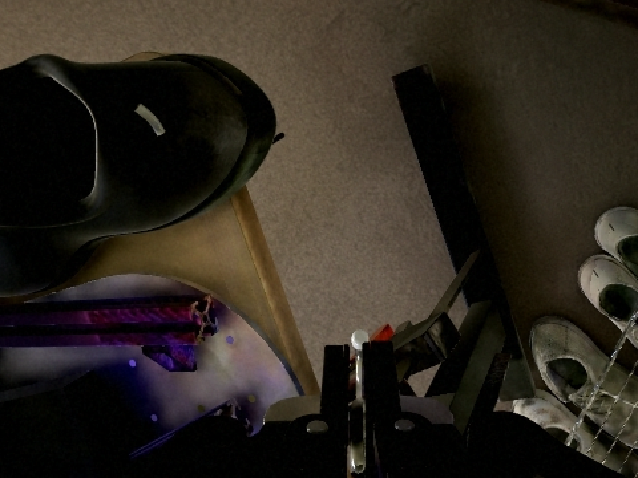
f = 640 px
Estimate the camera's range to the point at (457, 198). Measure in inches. 47.7
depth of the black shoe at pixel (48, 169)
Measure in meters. 0.394
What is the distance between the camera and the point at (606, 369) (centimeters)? 107.8
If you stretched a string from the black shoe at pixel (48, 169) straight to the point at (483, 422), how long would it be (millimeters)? 341
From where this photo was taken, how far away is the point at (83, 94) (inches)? 11.1
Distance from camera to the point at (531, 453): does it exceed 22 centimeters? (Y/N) N.
